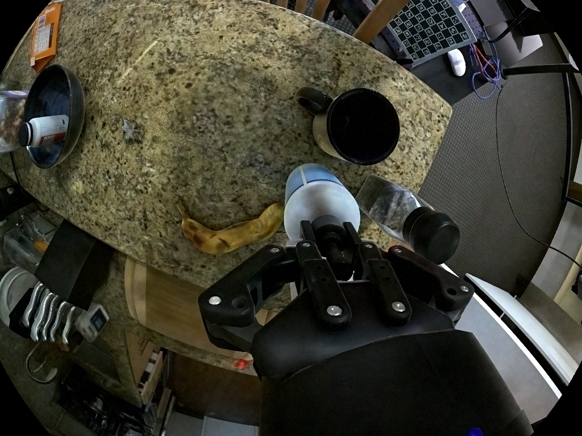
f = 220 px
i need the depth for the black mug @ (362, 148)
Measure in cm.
Roughly 29.1 cm.
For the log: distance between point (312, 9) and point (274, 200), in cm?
They're about 136.5 cm apart.
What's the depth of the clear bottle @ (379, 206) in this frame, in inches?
The camera is 10.2 in from the clear bottle @ (379, 206).
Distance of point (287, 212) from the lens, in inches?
Somewhere near 7.1 in.
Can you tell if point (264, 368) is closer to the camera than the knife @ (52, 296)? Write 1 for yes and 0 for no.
1
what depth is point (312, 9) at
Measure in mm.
Looks like 920 mm.
